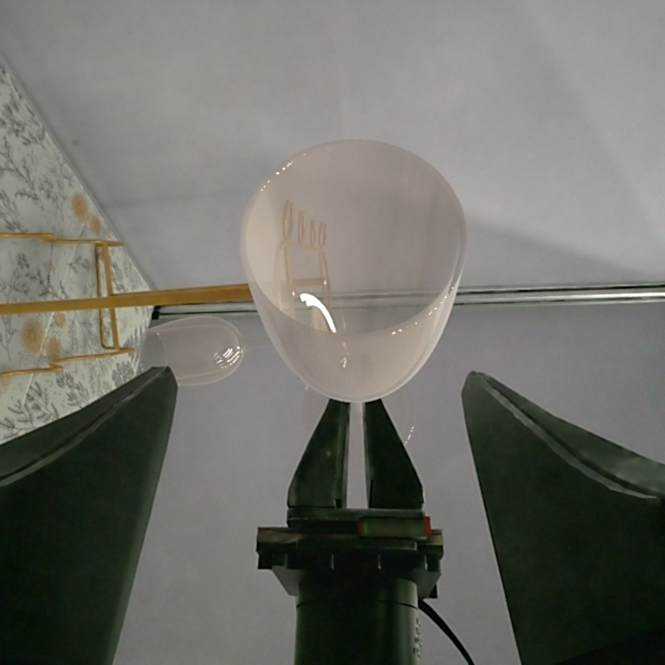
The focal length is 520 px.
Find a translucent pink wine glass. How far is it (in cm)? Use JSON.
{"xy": [347, 272], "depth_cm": 19.1}
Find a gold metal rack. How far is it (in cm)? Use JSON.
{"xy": [242, 289], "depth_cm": 43.4}
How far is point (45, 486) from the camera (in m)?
0.087
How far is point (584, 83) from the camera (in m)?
0.613
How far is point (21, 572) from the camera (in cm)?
8.1
